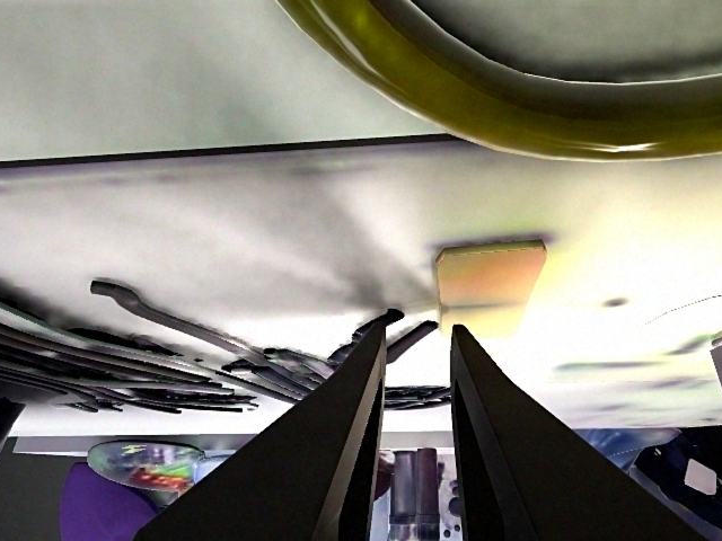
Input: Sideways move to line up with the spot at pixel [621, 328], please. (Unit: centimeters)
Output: Right 6.5 centimeters.
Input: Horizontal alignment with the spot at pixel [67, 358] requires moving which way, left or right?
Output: Left.
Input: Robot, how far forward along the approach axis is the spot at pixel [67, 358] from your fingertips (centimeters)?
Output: Around 1.1 centimeters.
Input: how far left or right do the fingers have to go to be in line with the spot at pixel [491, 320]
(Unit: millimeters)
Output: Right 21 millimeters.
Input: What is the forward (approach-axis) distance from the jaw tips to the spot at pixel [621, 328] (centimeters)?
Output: Around 1.6 centimeters.
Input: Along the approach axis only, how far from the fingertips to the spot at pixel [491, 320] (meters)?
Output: Around 0.007 meters.
